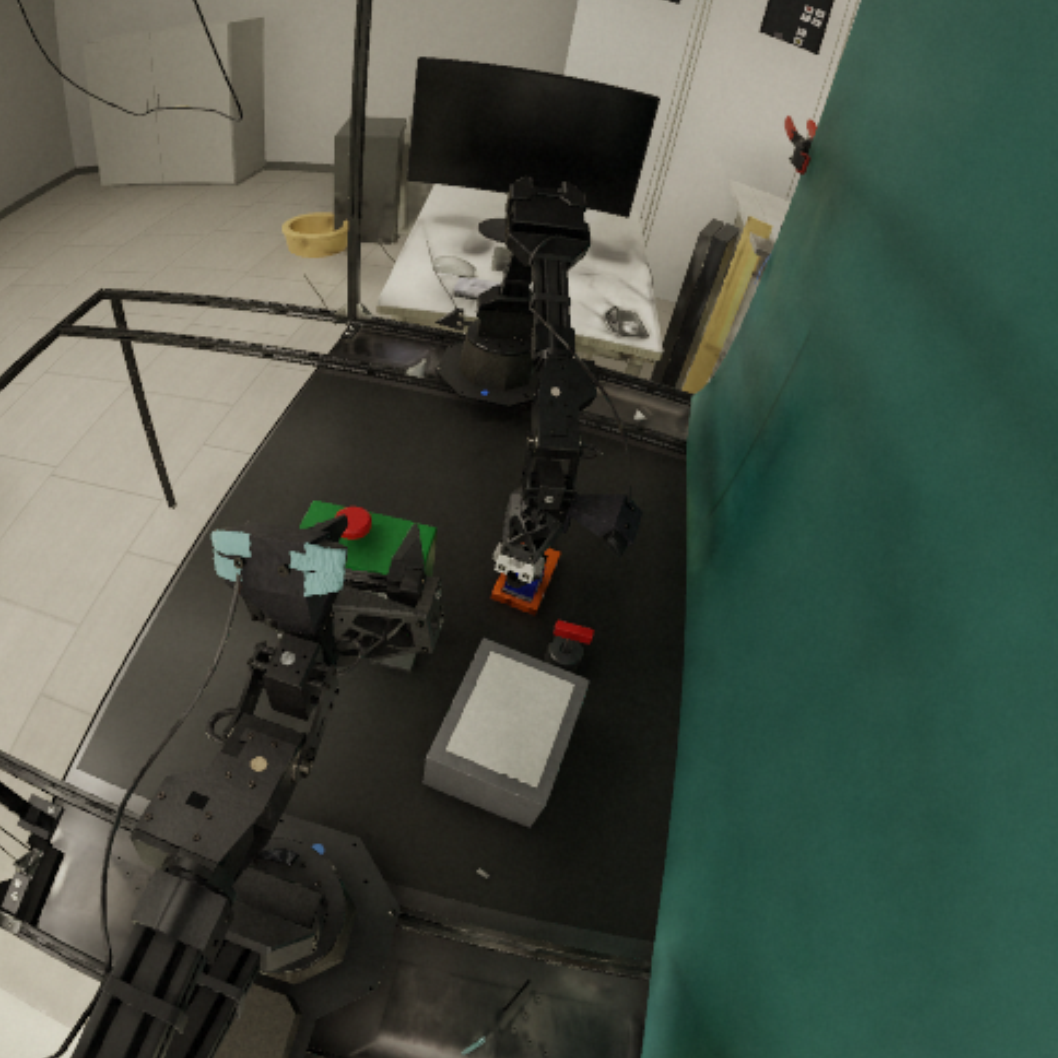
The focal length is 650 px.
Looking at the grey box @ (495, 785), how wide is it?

About 0.130 metres.

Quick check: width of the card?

About 0.101 metres.

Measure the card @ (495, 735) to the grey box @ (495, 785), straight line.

About 0.054 metres.

